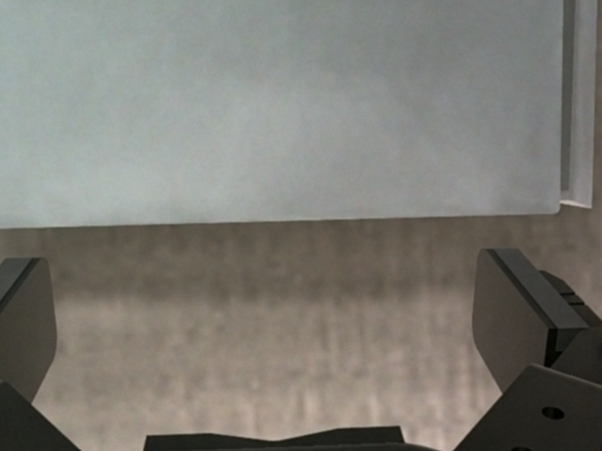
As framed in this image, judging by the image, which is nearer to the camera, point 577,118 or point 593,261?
point 577,118

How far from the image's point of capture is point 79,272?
0.174m

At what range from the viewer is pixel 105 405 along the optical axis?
0.584 ft

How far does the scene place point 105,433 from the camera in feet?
0.586

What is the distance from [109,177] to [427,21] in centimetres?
6.7

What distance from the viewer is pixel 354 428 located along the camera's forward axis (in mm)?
91

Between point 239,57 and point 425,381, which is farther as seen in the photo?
point 425,381

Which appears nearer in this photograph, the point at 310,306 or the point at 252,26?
the point at 252,26

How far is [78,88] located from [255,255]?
0.197 feet

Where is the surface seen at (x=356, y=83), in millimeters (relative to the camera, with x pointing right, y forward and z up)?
(11, 140, 27)

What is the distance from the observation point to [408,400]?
182 mm

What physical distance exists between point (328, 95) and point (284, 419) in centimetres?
8.4

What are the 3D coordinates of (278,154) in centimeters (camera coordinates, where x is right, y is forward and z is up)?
(-0.4, 14.0, 1.4)

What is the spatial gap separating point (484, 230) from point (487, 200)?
1.47 inches

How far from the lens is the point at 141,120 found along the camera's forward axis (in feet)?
0.452

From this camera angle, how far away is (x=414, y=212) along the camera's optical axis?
14.3 cm

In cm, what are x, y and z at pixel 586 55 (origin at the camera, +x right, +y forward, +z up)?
(5.6, 14.2, 3.3)

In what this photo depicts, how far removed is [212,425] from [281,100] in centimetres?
8.5

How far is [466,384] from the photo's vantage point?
0.600 ft

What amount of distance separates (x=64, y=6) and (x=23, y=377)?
0.067 meters

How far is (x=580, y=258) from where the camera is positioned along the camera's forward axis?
0.181 meters
